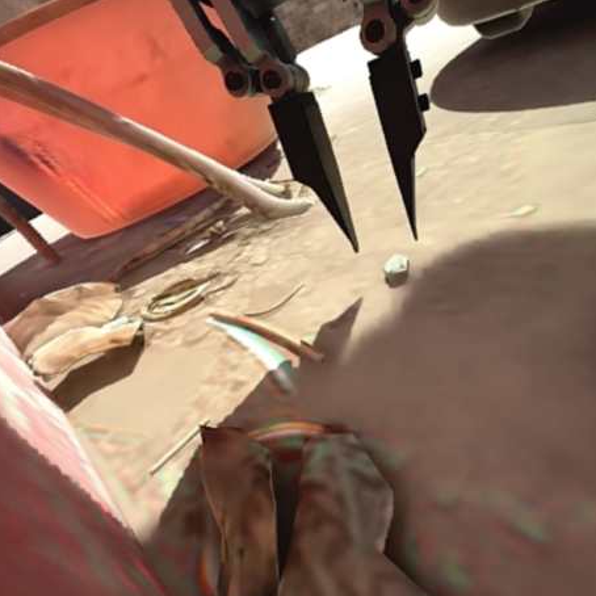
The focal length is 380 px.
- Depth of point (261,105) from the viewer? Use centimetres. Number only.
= 47.2
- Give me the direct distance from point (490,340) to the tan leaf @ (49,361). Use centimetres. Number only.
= 18.6
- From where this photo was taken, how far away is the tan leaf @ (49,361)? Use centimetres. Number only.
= 18.0
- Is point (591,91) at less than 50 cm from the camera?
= yes
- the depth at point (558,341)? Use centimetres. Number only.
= 9.6
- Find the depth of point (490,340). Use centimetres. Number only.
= 10.6
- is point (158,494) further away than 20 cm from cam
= no
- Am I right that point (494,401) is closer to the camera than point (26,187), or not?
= yes
